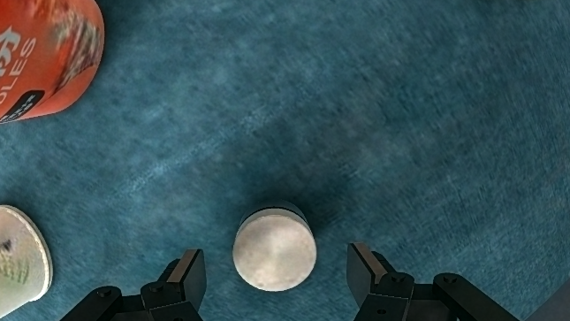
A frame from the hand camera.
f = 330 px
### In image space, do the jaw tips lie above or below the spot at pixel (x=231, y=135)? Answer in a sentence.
The jaw tips appear below the spot at pixel (x=231, y=135) in the photo.

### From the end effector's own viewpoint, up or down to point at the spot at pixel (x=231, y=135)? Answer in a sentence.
Move the hand up.

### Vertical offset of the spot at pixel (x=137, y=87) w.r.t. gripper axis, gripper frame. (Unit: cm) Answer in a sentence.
Jog 8.8 cm up.

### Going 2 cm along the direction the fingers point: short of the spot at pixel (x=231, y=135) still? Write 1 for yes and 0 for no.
1

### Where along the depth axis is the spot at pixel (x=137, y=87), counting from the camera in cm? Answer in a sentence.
It's 17.3 cm away.

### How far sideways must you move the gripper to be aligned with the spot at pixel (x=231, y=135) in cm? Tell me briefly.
Something like 2.3 cm left.

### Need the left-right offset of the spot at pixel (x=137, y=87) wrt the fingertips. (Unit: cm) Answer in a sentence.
My estimate is 7.8 cm left.

